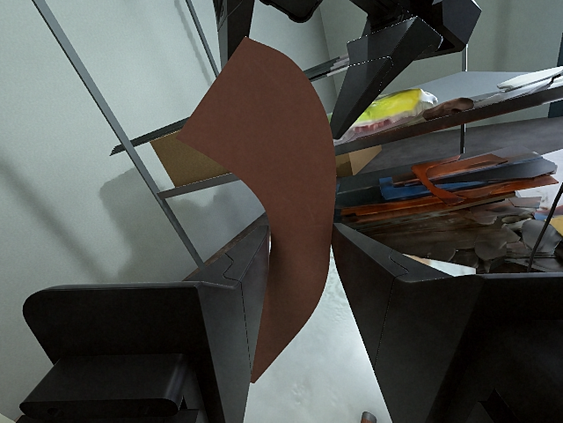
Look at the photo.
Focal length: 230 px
The depth of the long orange strip located at (401, 205) is 681 mm.
The surface at (403, 204) appears at a camera distance of 686 mm.
The depth at the surface at (135, 209) is 1115 mm.
